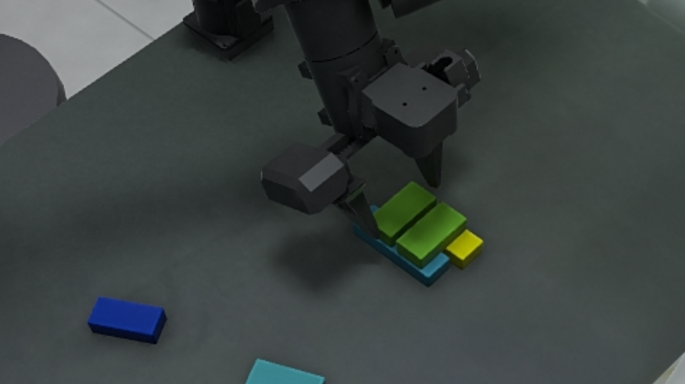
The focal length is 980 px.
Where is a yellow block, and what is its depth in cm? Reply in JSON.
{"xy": [467, 244], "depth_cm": 79.4}
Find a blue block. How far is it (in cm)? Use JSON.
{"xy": [114, 323], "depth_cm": 77.0}
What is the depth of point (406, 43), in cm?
95.0
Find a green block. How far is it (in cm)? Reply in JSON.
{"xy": [426, 247], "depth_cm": 77.5}
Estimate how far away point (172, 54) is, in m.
0.959
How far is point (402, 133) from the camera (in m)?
0.677
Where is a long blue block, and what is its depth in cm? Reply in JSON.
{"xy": [427, 278], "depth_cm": 78.0}
